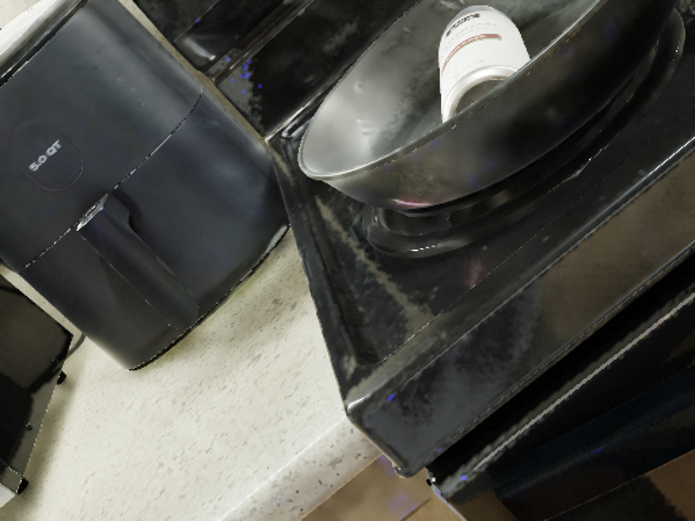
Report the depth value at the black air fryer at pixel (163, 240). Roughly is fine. About 75 centimetres
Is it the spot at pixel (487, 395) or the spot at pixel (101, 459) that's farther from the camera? The spot at pixel (101, 459)
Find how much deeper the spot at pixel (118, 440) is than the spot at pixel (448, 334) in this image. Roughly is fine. About 36 centimetres
